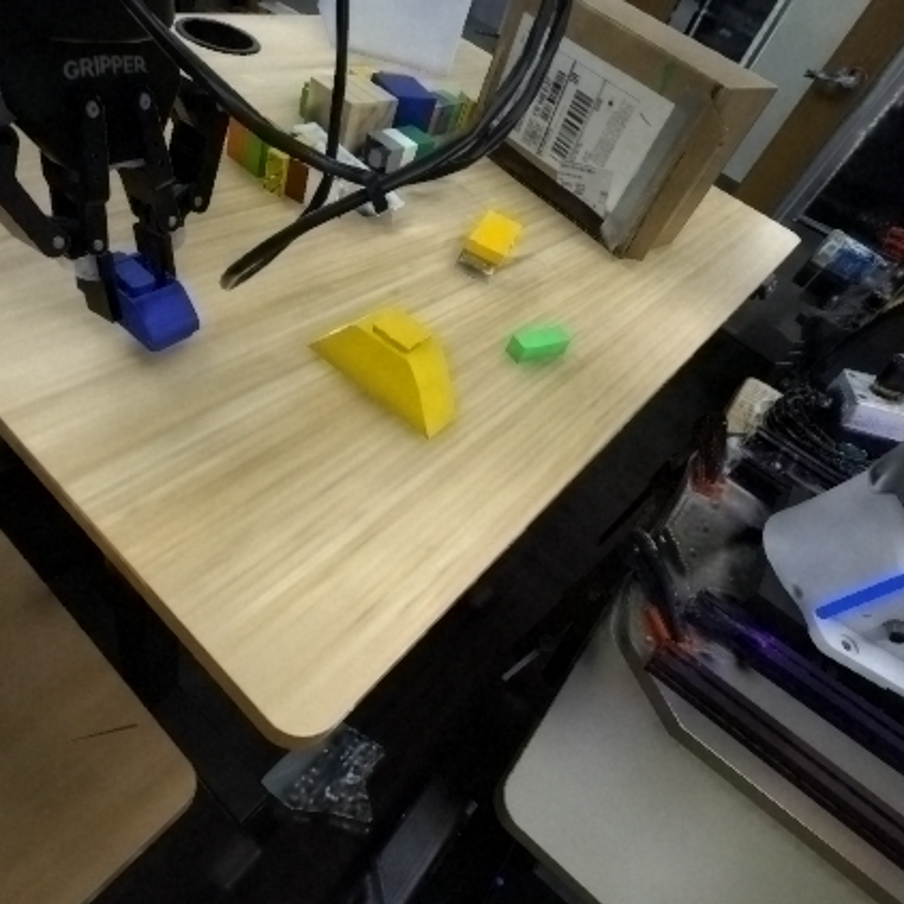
Measure the yellow arched block seen at x=384, y=341 for me, longest side. (Unit: cm) A rough figure will do. Digits only.
Answer:
8
How wide should I open the fingers to get around the yellow arched block seen at x=384, y=341? (Unit: cm) A rough figure will do. Digits only.
Answer:
5
From the camera's point of view, is the emergency stop box seen at x=885, y=416 or the dark blue curved brick seen at x=157, y=311 farther away?
Answer:
emergency stop box
Say the depth of the yellow arched block seen at x=384, y=341. (Unit: cm) A rough figure will do. Digits only.
Answer:
35
